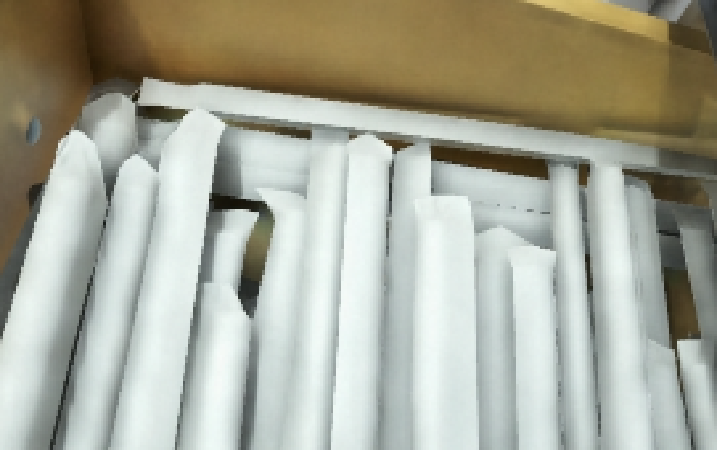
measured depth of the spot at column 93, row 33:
249 millimetres
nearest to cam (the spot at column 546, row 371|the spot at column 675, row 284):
The spot at column 546, row 371
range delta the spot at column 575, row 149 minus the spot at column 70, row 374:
70 millimetres
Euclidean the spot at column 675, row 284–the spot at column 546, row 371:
101 millimetres
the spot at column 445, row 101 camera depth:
255 millimetres
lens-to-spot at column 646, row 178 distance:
278 millimetres
